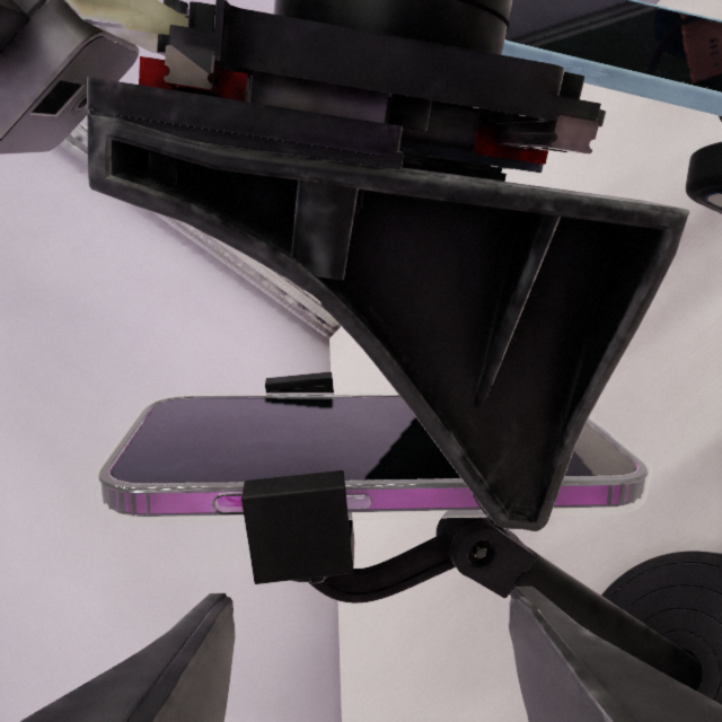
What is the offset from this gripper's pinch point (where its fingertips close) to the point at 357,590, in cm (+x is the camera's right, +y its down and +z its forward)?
(-0.5, 0.6, 5.4)

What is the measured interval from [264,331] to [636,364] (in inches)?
19.79

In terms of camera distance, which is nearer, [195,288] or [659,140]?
[659,140]

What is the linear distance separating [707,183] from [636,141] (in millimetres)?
408

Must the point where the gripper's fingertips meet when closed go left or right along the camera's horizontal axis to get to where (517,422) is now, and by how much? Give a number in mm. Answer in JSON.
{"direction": "right", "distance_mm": 32}

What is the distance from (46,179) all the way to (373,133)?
0.701 metres

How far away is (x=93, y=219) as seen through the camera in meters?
0.702

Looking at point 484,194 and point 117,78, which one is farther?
point 117,78

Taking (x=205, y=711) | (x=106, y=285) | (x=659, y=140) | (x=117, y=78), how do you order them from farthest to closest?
(x=106, y=285), (x=659, y=140), (x=117, y=78), (x=205, y=711)

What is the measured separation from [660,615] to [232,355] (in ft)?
1.720

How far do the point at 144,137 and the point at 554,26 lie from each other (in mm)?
320

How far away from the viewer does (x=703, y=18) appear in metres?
0.365

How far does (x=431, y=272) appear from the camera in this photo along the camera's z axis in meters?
0.129

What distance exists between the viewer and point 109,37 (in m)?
0.155

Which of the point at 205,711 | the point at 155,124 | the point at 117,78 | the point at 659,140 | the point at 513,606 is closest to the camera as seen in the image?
the point at 155,124

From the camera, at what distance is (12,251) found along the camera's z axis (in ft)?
1.876

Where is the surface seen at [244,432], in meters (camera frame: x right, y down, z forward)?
(-0.036, 0.022, 0.196)

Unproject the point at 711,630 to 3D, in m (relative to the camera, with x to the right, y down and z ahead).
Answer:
(0.143, 0.110, 0.261)

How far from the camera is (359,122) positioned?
0.100m

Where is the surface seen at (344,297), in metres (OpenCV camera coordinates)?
(-0.003, -0.012, 0.123)

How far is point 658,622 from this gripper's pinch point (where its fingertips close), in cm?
18.8

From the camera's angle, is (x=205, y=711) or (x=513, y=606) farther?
(x=513, y=606)

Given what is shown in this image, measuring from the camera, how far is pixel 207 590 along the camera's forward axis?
1.523 ft

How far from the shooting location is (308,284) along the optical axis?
0.114 metres

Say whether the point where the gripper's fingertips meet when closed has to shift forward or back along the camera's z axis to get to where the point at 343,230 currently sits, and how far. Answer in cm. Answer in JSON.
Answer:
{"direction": "back", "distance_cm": 3.9}

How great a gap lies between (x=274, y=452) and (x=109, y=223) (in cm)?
62.5

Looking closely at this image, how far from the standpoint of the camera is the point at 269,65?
12.6 centimetres
